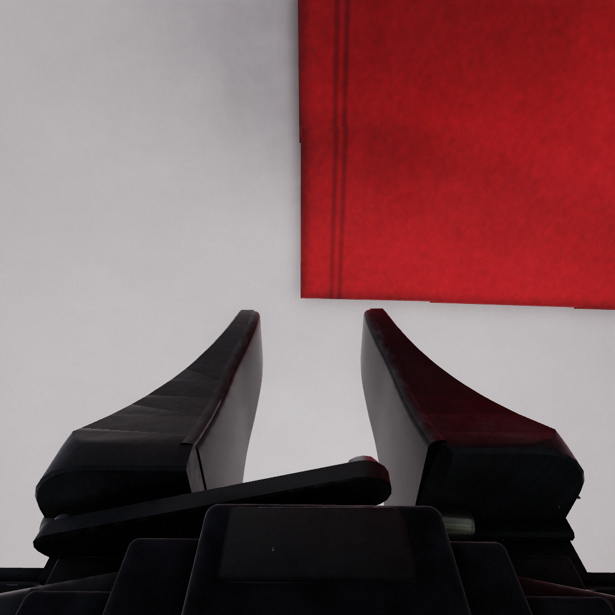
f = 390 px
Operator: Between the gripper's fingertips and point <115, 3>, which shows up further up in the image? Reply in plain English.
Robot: Point <115, 3> is further up in the image.
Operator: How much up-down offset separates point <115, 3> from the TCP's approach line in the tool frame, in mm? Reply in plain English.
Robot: Around 97 mm up, I think.
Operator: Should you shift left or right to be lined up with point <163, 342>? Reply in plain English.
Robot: Left, I think.
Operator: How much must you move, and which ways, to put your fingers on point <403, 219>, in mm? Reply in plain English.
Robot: Estimate: 41 mm to the right, 18 mm up and 64 mm forward.
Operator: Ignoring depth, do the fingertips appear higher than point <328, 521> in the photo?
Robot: Yes.
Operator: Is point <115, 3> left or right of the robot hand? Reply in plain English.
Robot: My answer: left.
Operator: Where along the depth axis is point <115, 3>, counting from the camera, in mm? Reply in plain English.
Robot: Around 155 mm.
